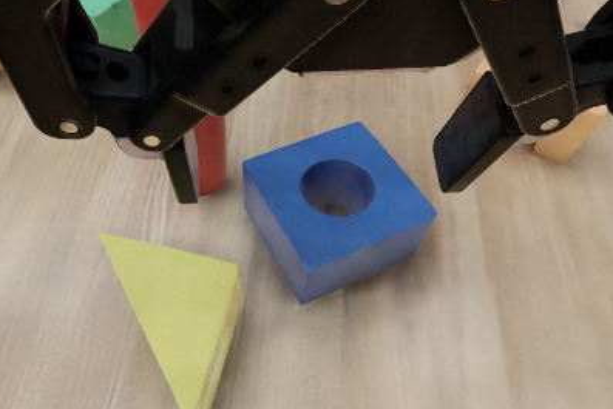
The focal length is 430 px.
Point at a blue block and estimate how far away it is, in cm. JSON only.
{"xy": [323, 256], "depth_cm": 20.1}
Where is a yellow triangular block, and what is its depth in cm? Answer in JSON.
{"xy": [178, 332], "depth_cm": 18.1}
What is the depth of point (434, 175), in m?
0.276
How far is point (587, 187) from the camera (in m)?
0.269
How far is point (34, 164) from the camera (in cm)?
28.4
